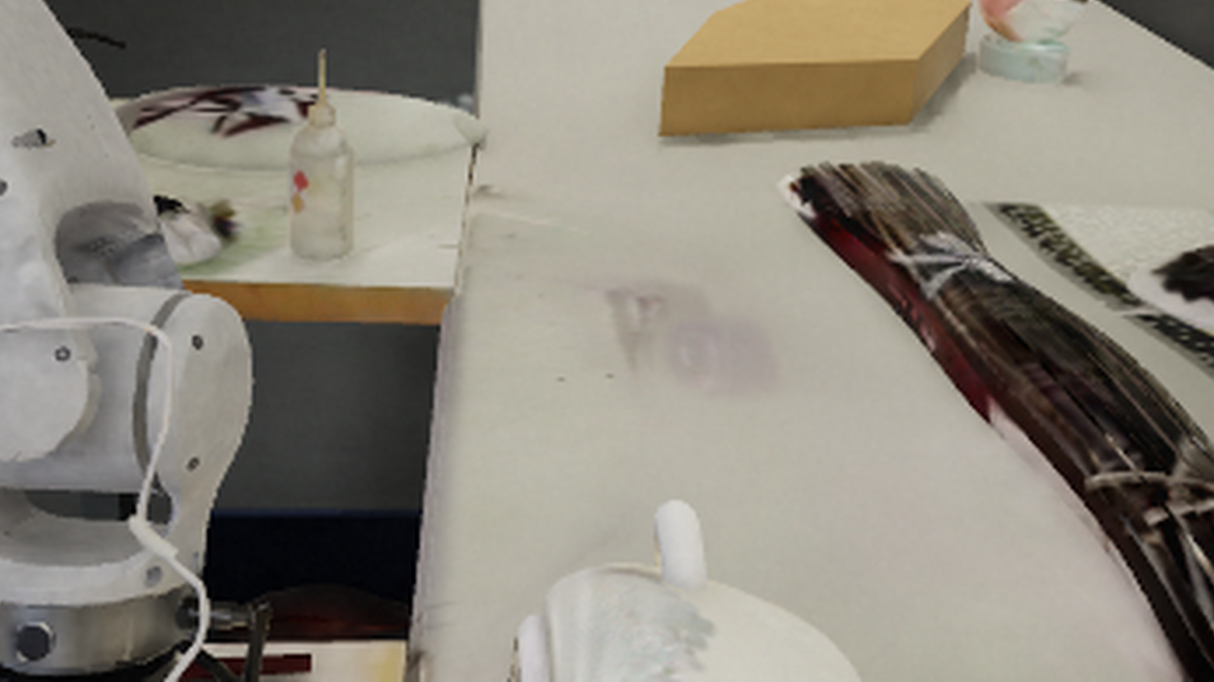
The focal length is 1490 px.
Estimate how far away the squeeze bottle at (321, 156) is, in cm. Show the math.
Physical size ≈ 19.5 cm
Endpoints: (321, 52), (321, 258)
Apparent size = 258 − 52 = 206 px
Depth = focal length × physical size ÷ apparent size = 1490 × 19.5 ÷ 206 = 141.0 cm
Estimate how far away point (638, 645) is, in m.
0.49
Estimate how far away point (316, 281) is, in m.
1.36
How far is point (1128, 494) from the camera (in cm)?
106.9
